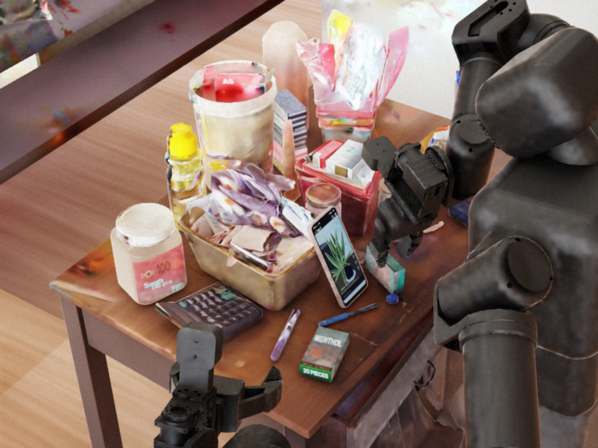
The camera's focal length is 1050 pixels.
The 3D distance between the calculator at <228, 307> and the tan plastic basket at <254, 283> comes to 0.06 m.
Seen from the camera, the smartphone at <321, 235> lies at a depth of 1.79 m.
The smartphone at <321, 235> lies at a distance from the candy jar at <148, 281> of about 0.31 m.
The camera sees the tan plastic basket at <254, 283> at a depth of 1.80 m.
